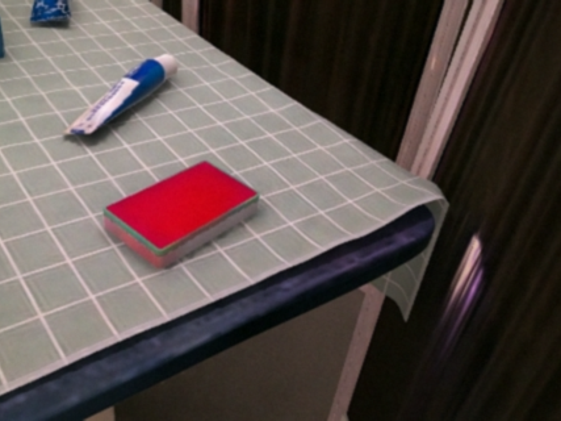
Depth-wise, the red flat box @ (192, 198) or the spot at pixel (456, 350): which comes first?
The red flat box @ (192, 198)
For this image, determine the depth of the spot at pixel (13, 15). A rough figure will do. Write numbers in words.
Eighty-eight centimetres
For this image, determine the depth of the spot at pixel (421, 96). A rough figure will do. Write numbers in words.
One hundred twenty-three centimetres
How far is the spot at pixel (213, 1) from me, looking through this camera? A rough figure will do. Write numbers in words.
One hundred eighteen centimetres
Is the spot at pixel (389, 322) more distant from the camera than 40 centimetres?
Yes
